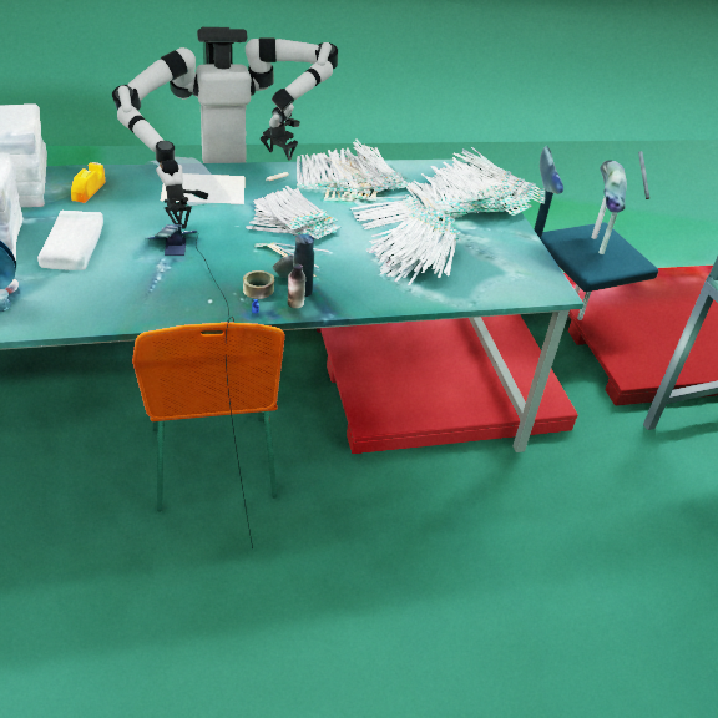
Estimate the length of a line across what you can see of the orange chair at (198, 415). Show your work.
Physical span ≈ 40.5 cm
Opposite edges: (151, 421), (276, 406)
Span in pixels = √((276 - 151)² + (421 - 406)²) = 126 px
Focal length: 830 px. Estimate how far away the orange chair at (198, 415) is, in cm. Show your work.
Depth = focal length × physical span / span in pixels = 830 × 40.5 / 126 = 266.8 cm
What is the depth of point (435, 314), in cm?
272.1
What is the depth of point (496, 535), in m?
3.046
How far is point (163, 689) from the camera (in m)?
2.470
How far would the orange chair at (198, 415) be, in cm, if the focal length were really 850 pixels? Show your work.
Depth = focal length × physical span / span in pixels = 850 × 40.5 / 126 = 273.2 cm
